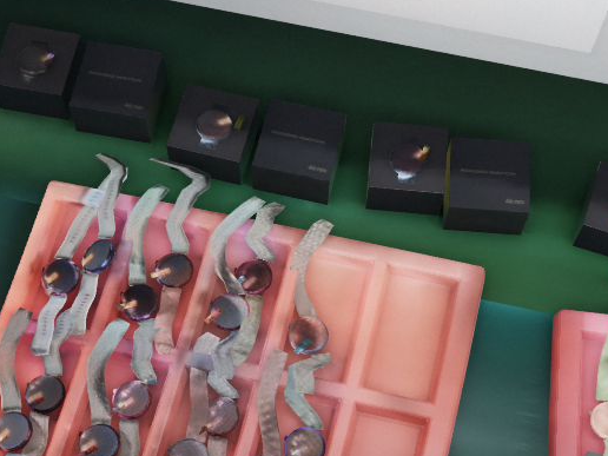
[request] The grey strap watch near (x=233, y=310) is how far from the camera in cm? Don't use digits.
[reply] one hundred thirty-nine centimetres
[request] how far is the grey strap watch near (x=233, y=310) from the spot at (x=196, y=258) in real life
(Unit: cm) Don't use digits.
[reply] nine centimetres
[request] Taking depth into account, what's the distance between the spot at (x=117, y=329) and the spot at (x=63, y=455) in cm? Don't use digits.
[reply] fifteen centimetres
[request] What is the depth value of the spot at (x=117, y=329) in cm? Don't use digits.
[reply] one hundred thirty-seven centimetres
[request] What depth would a depth sensor at the camera report for the spot at (x=196, y=258) in cm? Don't use digits.
[reply] one hundred forty-three centimetres
